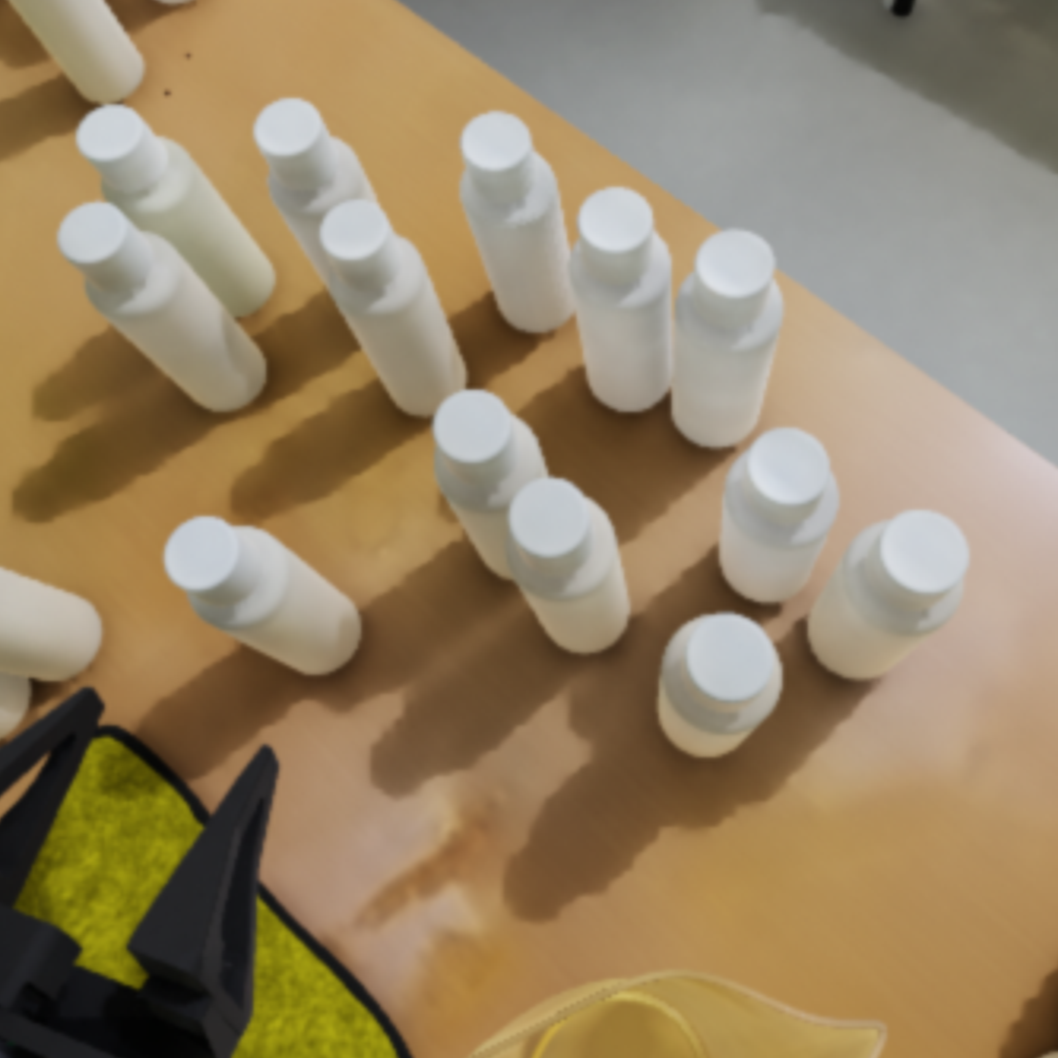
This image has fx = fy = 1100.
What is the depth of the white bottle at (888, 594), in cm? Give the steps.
Actual span ≈ 3.6 cm
Opposite edges: (845, 551), (930, 636)
Span in the image = √((930 − 845)² + (636 − 551)²) = 120 px
Depth = focal length × actual span ÷ span in the image = 1100 × 3.6 ÷ 120 = 33.0 cm
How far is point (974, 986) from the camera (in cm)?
39.3
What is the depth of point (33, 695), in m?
0.474
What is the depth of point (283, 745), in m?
0.453
